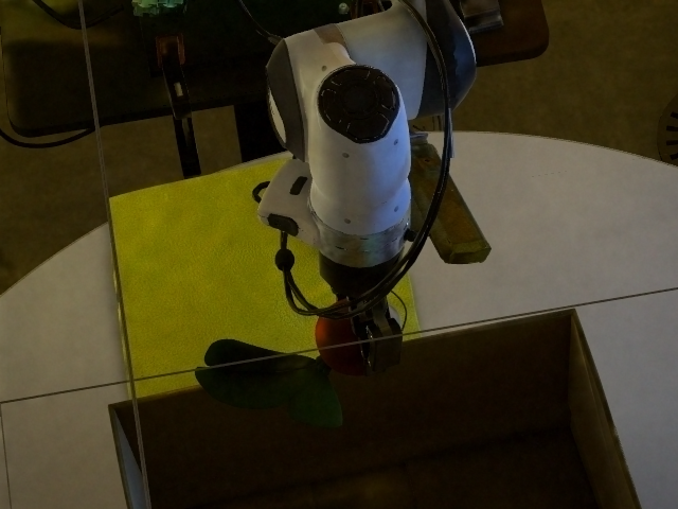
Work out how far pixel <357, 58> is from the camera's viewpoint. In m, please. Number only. 2.15
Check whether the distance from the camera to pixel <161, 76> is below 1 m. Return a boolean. False
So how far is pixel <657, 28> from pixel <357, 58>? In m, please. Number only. 1.69
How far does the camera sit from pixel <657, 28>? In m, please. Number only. 3.76
